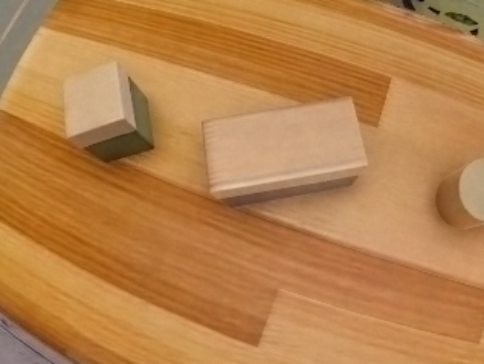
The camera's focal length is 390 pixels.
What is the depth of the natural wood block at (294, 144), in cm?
14.8
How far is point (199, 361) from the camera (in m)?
0.163
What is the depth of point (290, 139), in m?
0.148
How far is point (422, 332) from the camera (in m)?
0.168
